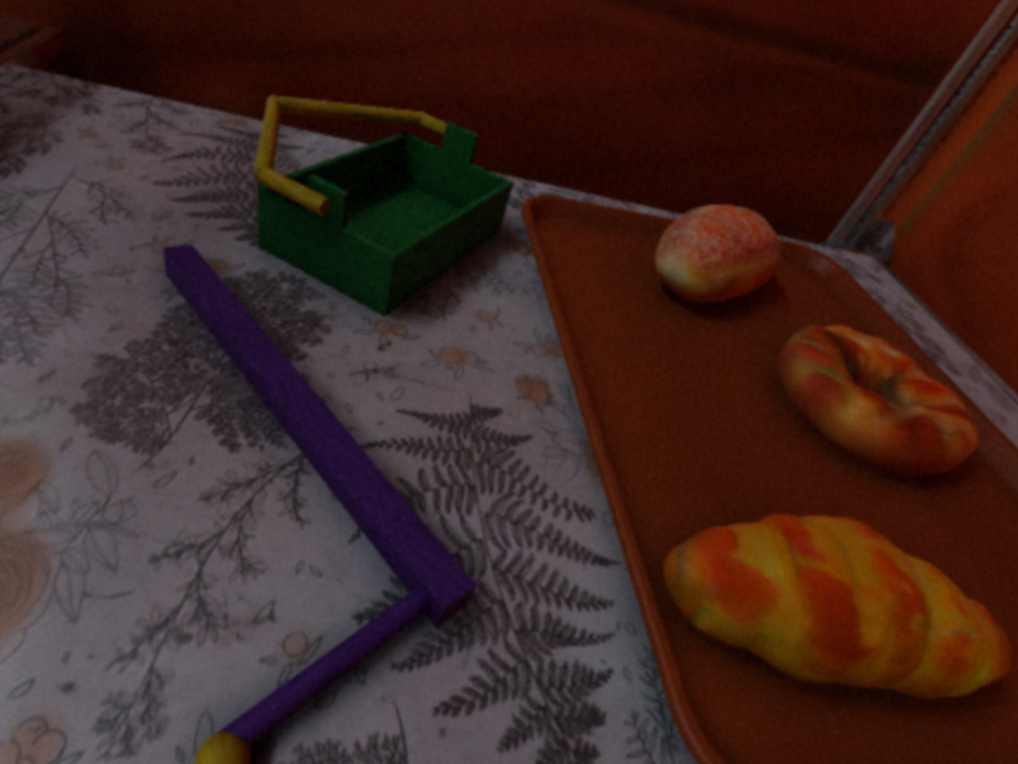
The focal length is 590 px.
what's the real distance the oval bread at (x=697, y=262) to the pole at (x=284, y=393)
I need it in millimetres. Number only. 254
Which is nearer to the camera, would you say: the pole or the curved bread at (x=841, y=392)? pole
The yellow fake bread at (x=775, y=589) — real length? I need it in millimetres. Number only. 126
What is the depth value of the yellow fake bread at (x=775, y=589)? I need it in millimetres. Number only. 198
